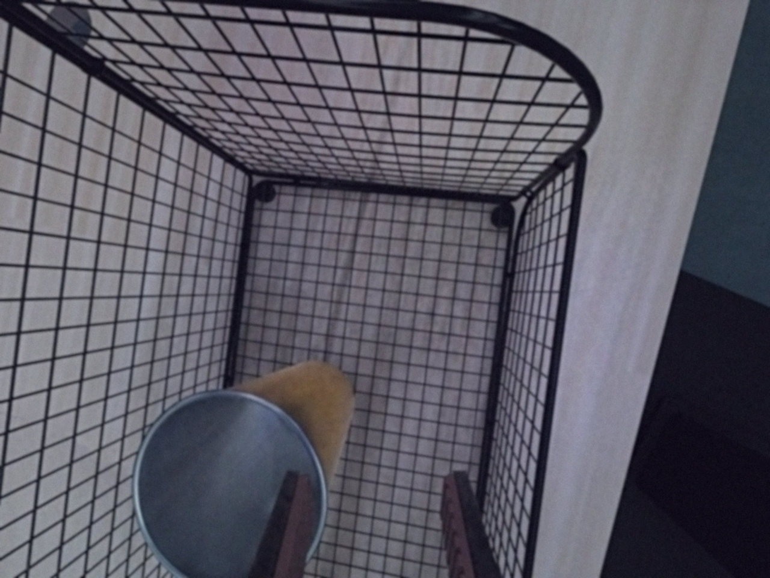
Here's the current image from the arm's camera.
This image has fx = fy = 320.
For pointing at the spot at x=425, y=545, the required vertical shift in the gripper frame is down.
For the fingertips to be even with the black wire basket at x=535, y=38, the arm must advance 3.5 cm.
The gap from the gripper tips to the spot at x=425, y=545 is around 18.0 cm.
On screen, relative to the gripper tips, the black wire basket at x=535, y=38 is higher.
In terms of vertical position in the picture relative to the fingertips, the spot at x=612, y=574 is further down.
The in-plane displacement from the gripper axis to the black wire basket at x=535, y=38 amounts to 4.0 cm right and 12.4 cm up.
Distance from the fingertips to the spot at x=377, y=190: 19.3 cm.
